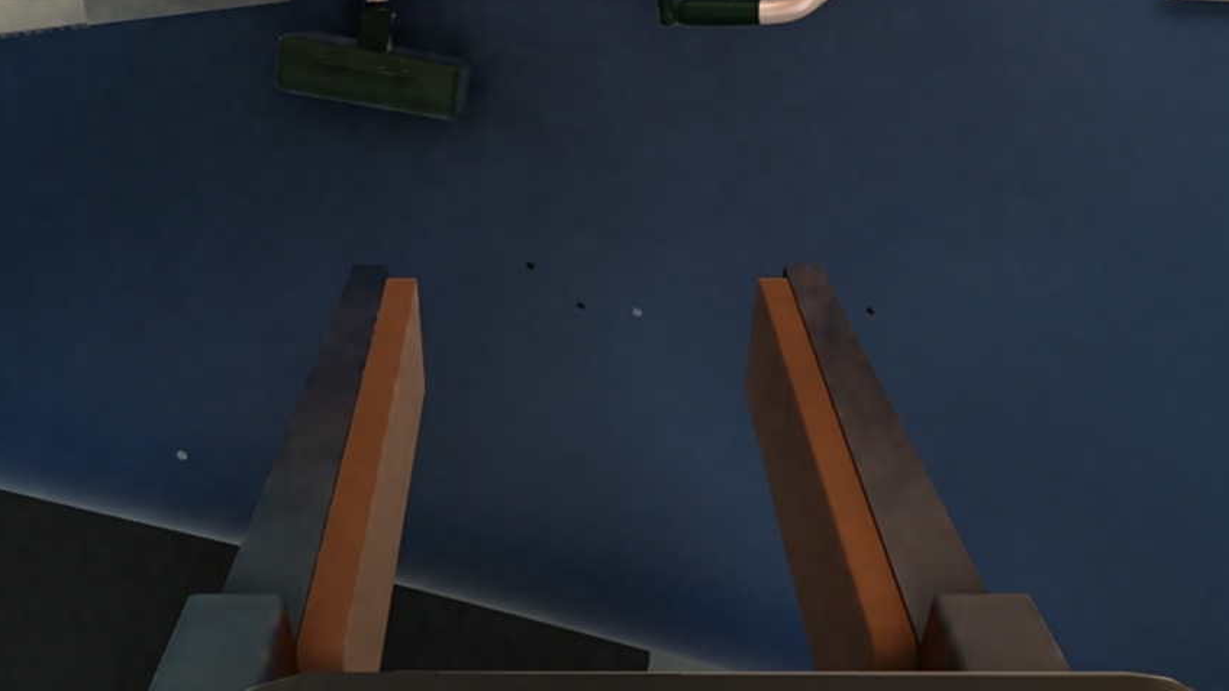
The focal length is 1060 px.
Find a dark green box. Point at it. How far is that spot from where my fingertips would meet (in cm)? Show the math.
Where the fingertips would meet: pixel (585, 332), depth ~ 11.4 cm
Dark green box: pixel (406, 74), depth ~ 23.5 cm
Ahead = object depth - fingertip depth = 23.5 - 11.4 = 12.1 cm
Right of the fingertips ~ -3.6 cm
Down from the fingertips ~ -4.5 cm
Total distance = sqrt(ahead**2 + right**2 + down**2) = sqrt(12.1**2 + (-3.6)**2 + (-4.5)**2) = 13.4 cm
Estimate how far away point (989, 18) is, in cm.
26.7
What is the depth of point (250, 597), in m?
0.067
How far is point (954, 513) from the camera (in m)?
0.291
